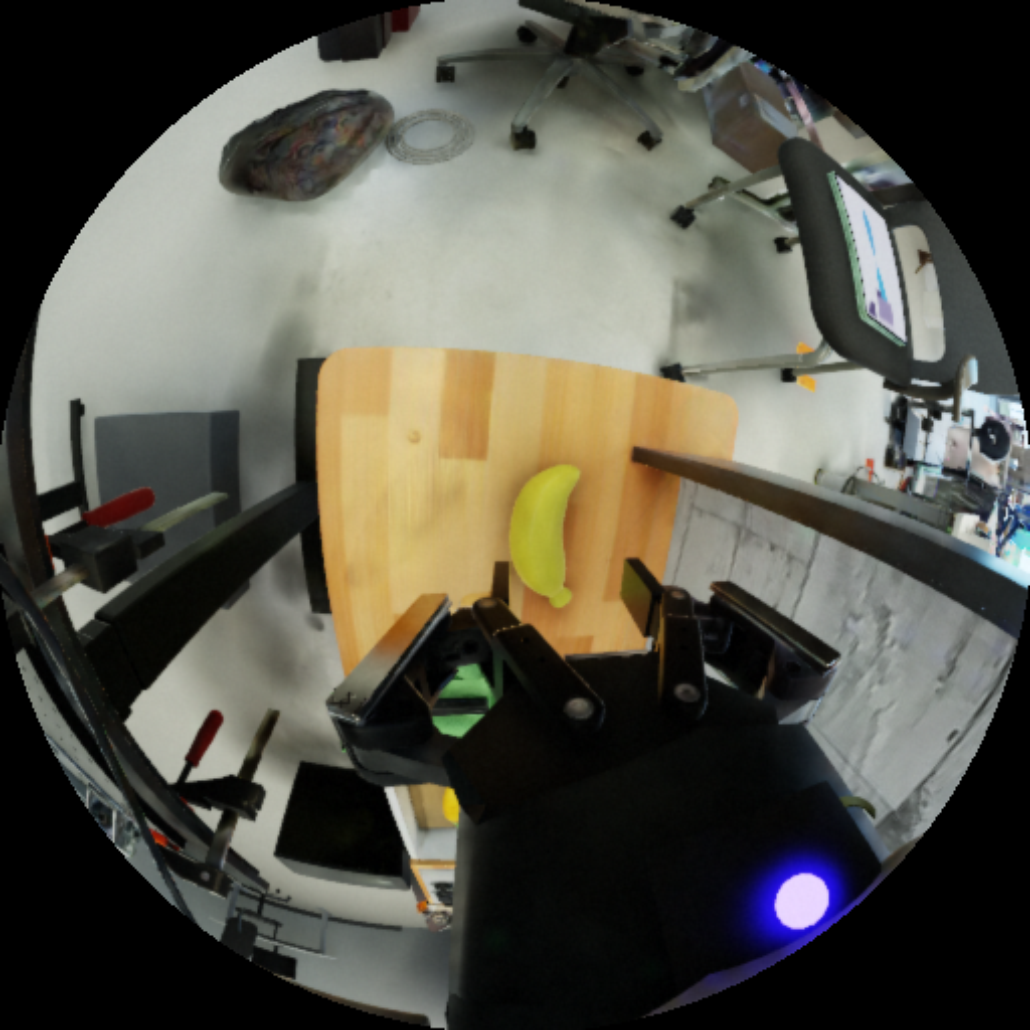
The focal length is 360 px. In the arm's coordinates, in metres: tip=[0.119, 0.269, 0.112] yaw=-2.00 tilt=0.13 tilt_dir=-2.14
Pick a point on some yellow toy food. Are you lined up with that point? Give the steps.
Yellow toy food: pixel (536, 548)
Where the gripper would land: (550, 548)
Offset right in the image: about -0.008 m
Offset up in the image: about 0.001 m
Image right, in the arm's axes = (cos(yaw), sin(yaw)) = (cos(-2.00), sin(-2.00)) = (-0.416, -0.909)
Image up, in the arm's axes = (-sin(yaw), cos(yaw)) = (0.909, -0.416)
Move = offset right * image right + offset up * image up = -0.008 * (-0.416, -0.909) + 0.001 * (0.909, -0.416) = (0.004, 0.007) m
Target = tip + move = (0.119, 0.269) + (0.004, 0.007) = (0.123, 0.276) m
Distance to move = sqrt(0.004^2 + 0.007^2) = 0.008 m
Lined up (within 0.02 m)? 0.008 < 0.02, so yes
